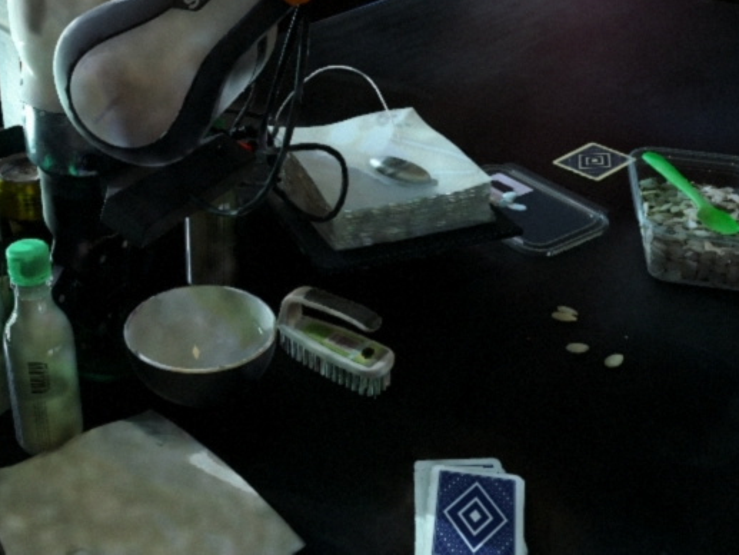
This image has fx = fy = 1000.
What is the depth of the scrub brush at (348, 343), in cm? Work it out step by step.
Physical span ≈ 10.4 cm
Edges: (280, 311), (392, 364)
Span in pixels = √((392 - 280)² + (364 - 311)²) = 124 px
Distance = focal length · physical span / span in pixels = 1000 · 10.4 / 124 = 83.9 cm
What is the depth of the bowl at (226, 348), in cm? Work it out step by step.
Physical span ≈ 11.0 cm
Edges: (125, 347), (275, 347)
Span in pixels = 275 - 125 = 150 px
Distance = focal length · physical span / span in pixels = 1000 · 11.0 / 150 = 73.3 cm
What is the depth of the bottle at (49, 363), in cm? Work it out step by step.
Physical span ≈ 4.7 cm
Edges: (7, 370), (76, 360)
Span in pixels = √((76 - 7)² + (370 - 360)²) = 70 px
Distance = focal length · physical span / span in pixels = 1000 · 4.7 / 70 = 67.1 cm
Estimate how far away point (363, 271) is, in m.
0.958
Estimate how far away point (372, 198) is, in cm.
92.0
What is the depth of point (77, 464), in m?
0.695
